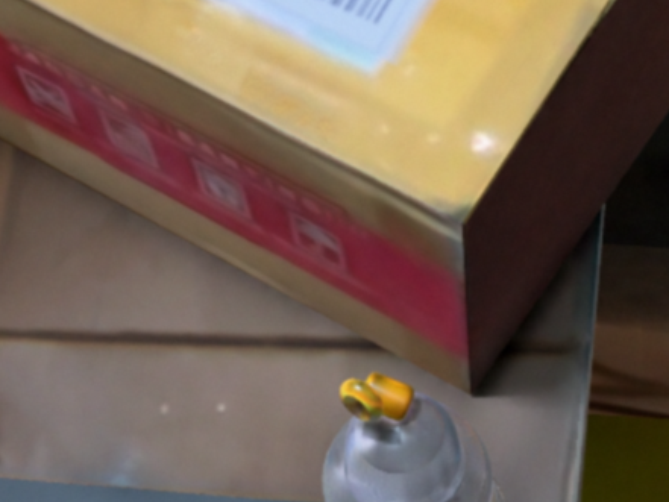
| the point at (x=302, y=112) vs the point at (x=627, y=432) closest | The point at (x=302, y=112). |
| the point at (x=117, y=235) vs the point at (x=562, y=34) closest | The point at (x=562, y=34). |
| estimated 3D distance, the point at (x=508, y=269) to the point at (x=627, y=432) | 81.1 cm. |
